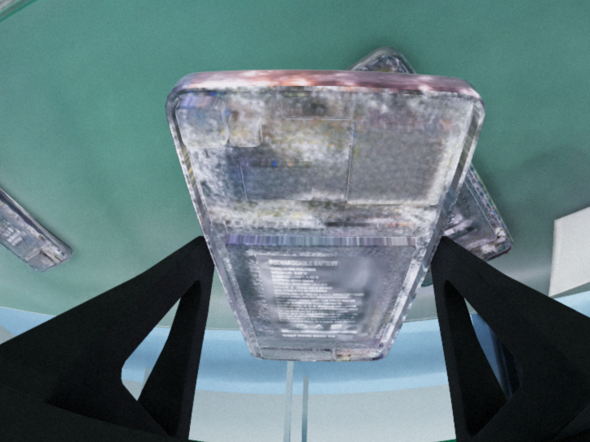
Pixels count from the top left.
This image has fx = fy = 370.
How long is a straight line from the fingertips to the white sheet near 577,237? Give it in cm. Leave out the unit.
21.0
